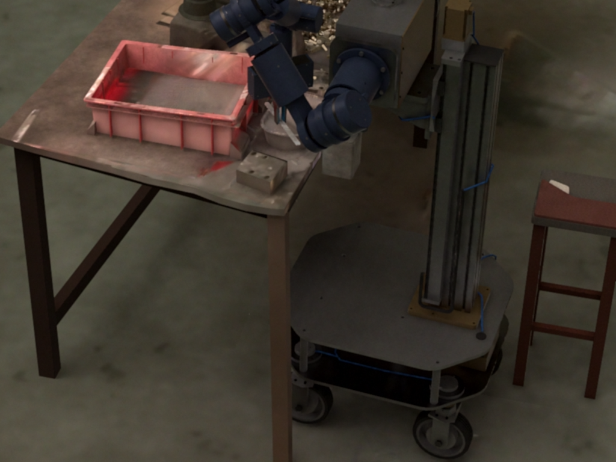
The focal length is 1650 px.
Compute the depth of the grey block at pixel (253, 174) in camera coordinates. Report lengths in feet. 13.3
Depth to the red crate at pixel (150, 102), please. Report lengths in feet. 14.1
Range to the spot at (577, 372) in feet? 15.9
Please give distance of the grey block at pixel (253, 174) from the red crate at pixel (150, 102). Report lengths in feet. 1.4
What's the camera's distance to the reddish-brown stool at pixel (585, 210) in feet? 14.5
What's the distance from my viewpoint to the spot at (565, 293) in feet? 15.7
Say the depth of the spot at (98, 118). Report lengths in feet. 13.8
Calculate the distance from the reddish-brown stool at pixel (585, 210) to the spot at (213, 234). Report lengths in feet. 4.5
